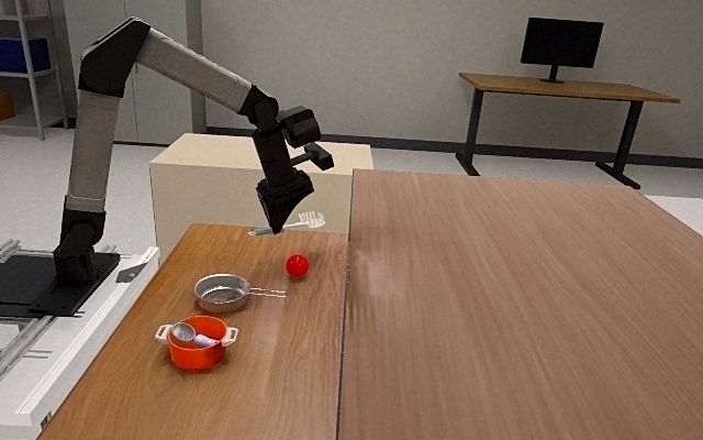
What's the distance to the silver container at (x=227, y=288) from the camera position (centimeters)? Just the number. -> 94.8
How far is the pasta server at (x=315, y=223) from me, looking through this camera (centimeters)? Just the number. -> 106.2
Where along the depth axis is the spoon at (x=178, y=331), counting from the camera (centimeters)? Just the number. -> 77.2
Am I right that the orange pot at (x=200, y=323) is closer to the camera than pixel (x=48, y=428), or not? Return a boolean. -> False
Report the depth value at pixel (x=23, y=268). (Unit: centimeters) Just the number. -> 91.4
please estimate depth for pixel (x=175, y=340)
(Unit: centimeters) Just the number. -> 75.1
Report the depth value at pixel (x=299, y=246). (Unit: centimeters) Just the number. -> 113.0
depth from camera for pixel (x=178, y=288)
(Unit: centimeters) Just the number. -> 93.9
